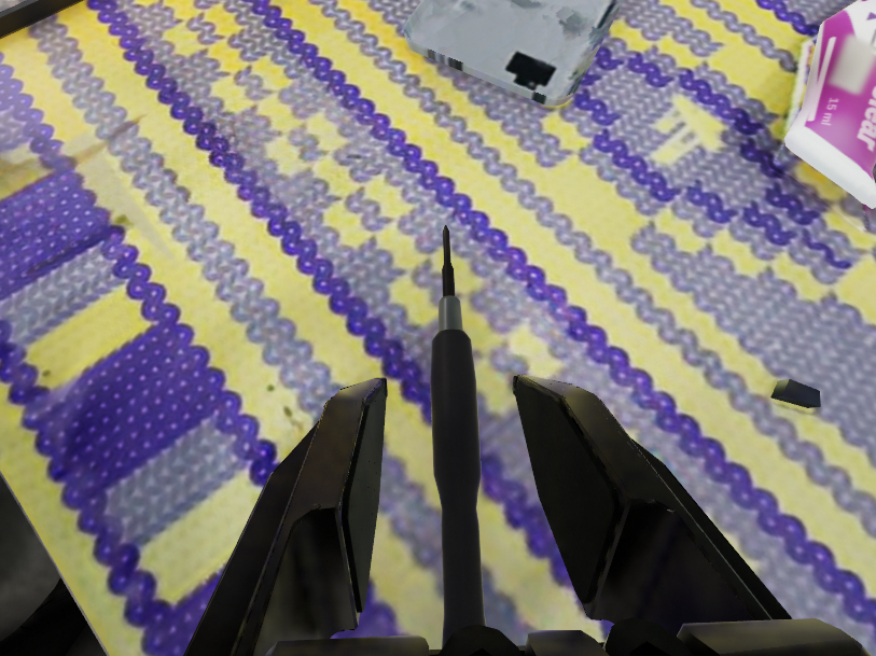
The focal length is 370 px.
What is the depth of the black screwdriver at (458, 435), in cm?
10.2
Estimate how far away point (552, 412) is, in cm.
7.4
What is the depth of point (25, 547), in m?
0.14
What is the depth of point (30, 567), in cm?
14.5
